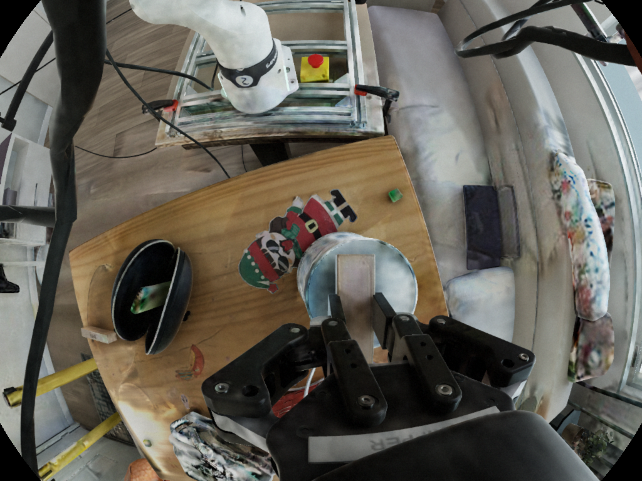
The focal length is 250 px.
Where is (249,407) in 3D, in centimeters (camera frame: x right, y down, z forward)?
(-2.2, 5.2, 6.5)

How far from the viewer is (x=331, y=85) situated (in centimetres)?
53.1

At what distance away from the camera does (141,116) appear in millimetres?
1288

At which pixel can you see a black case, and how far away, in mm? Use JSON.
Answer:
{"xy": [135, 274], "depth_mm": 293}

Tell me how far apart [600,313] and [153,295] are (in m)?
1.127

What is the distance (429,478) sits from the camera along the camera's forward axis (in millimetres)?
23

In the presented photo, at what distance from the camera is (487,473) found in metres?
0.020

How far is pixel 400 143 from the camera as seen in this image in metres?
0.999

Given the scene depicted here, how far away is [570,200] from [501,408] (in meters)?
0.912

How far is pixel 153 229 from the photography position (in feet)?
1.037

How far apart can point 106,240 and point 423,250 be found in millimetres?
487

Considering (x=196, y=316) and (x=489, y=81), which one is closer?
(x=196, y=316)

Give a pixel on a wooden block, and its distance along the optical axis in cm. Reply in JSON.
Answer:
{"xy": [93, 331], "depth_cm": 28.4}

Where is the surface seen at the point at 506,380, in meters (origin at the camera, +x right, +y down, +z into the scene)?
(0.072, 0.054, 0.069)

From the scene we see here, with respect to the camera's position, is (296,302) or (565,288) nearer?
(296,302)

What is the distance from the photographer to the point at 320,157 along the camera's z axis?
325 millimetres

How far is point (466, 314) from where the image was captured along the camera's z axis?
0.771 metres

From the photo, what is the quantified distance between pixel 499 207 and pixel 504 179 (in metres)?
0.126

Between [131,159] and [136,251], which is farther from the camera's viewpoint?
[131,159]
